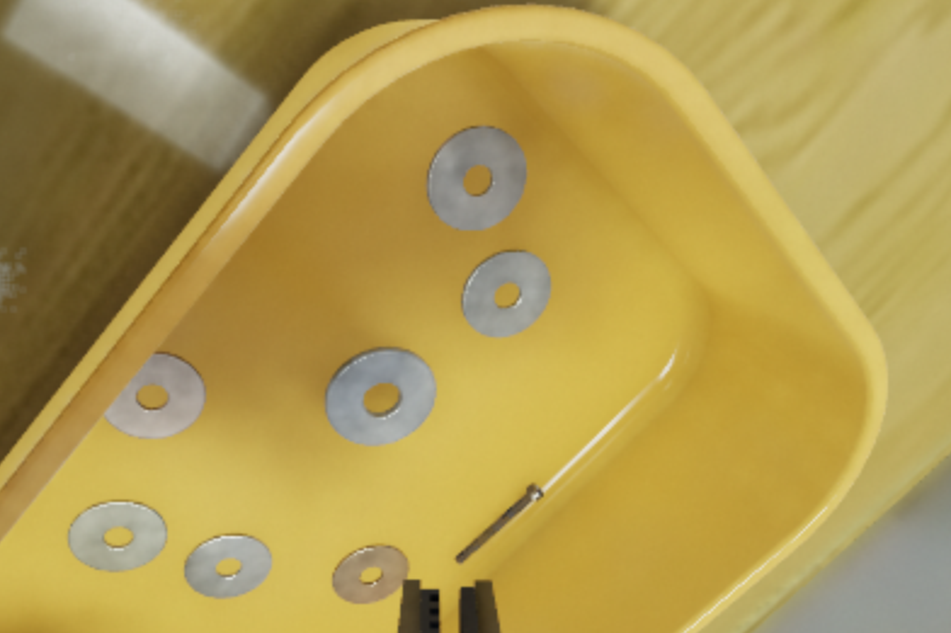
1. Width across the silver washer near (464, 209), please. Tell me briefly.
Around 0.024 m, I'd say.
